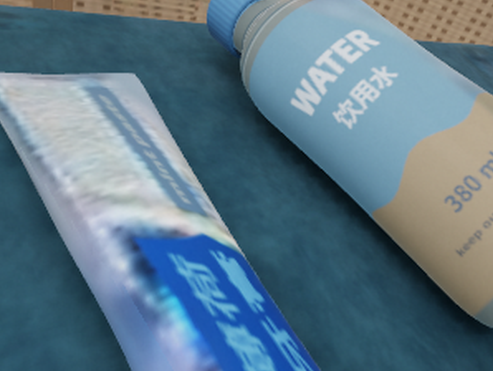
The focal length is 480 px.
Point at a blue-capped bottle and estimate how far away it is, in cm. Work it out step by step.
Location: (335, 80)
Endpoints: (348, 193), (462, 75)
Size in the image = sqrt((462 - 348)**2 + (193 - 75)**2) = 164 px
Real size ~ 5.4 cm
Distance = focal length * real size / size in the image = 480 * 5.4 / 164 = 15.8 cm
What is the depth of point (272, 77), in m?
0.170
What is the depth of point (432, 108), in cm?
14.8
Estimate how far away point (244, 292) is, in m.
0.110
